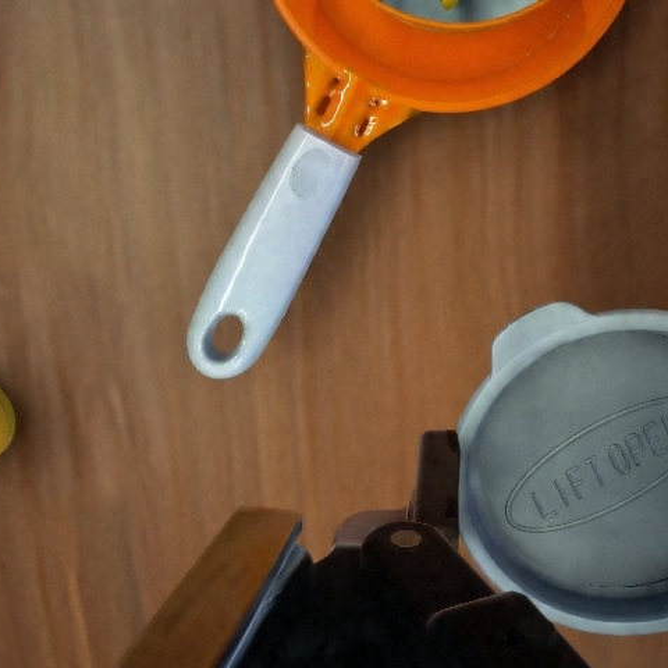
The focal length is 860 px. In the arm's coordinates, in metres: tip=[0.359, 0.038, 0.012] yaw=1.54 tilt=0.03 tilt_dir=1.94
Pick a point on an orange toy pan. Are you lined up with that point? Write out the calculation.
Orange toy pan: pixel (361, 61)
Spot straight below the gripper: (557, 336)
Offset right in the picture ~ -0.054 m
Offset up in the picture ~ 0.074 m
Picture right, in the arm's axes = (cos(yaw), sin(yaw)) = (cos(1.54), sin(1.54)) = (0.031, 1.000)
Picture up, in the arm's axes = (-sin(yaw), cos(yaw)) = (-1.000, 0.031)
Move = offset right * picture right + offset up * picture up = -0.054 * (0.031, 1.000) + 0.074 * (-1.000, 0.031) = (-0.076, -0.052) m
Target = tip + move = (0.359, 0.038) + (-0.076, -0.052) = (0.283, -0.014) m
Length of the move = sqrt((-0.076)**2 + (-0.052)**2) = 0.092 m
Lined up (within 0.02 m)? 0.092 >= 0.02, so no
